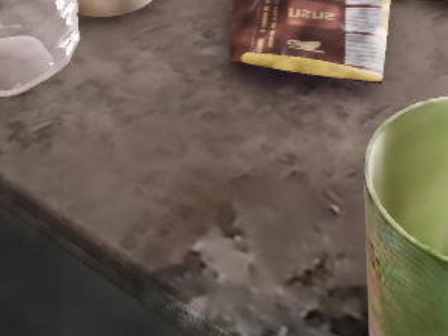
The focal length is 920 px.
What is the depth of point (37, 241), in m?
0.343
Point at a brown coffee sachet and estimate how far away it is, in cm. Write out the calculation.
Pixel: (341, 26)
Opposite edges: (233, 15), (386, 40)
Size in pixels = sqrt((386 - 233)^2 + (40 - 15)^2) = 155 px
True size ≈ 7.2 cm
Distance from the camera = focal length * true size / size in pixels = 920 * 7.2 / 155 = 42.7 cm
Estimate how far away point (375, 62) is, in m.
0.397
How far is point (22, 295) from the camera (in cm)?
37.9
